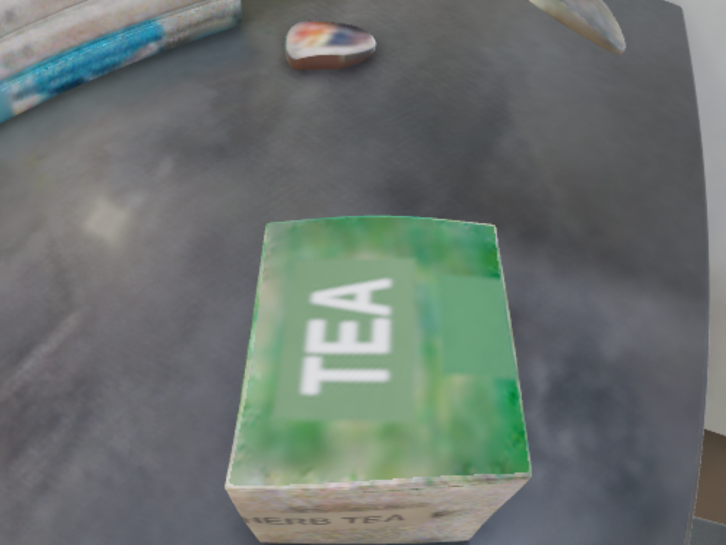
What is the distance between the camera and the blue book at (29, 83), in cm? I'd say 33.0 centimeters.
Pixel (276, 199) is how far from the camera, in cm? 28.8 centimeters from the camera.
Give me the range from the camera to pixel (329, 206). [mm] Roughly 286 millimeters.
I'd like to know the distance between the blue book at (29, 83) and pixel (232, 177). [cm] I'd say 17.6 centimeters.
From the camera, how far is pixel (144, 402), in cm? Roughly 21.7 centimeters.
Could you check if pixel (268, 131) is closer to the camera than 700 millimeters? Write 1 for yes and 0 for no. 1
